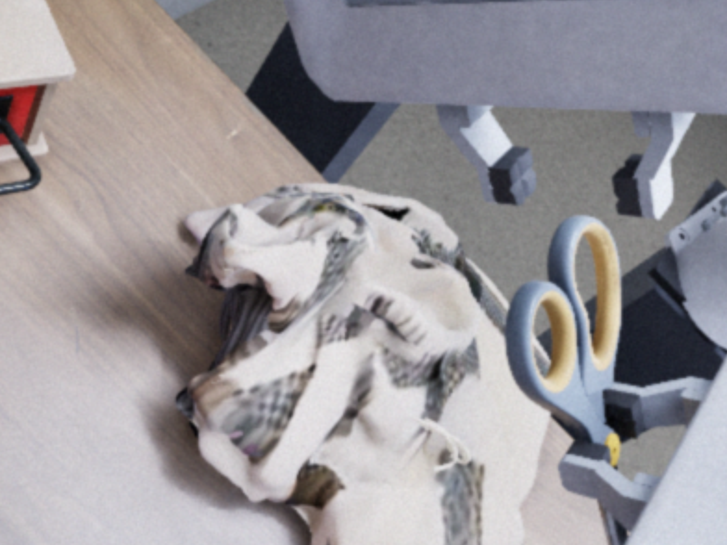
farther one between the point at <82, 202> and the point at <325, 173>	point at <325, 173>
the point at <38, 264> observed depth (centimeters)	75
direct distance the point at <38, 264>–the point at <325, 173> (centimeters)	58
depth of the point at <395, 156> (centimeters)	217
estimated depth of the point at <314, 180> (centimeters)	90
